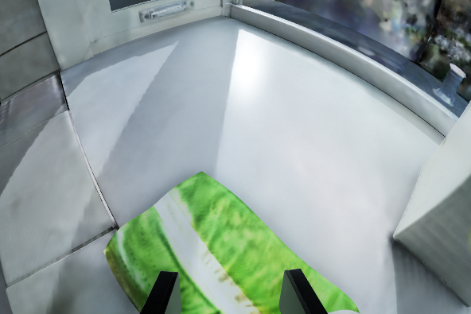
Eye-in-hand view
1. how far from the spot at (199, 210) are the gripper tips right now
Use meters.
approximately 0.051 meters
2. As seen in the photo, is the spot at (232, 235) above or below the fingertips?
above
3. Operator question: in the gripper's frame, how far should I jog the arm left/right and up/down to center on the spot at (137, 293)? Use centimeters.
left 4.3 centimeters, then down 1.4 centimeters
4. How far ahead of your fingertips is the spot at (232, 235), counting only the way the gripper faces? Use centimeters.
approximately 3.2 centimeters
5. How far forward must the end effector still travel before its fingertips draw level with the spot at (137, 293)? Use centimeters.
approximately 1.0 centimeters
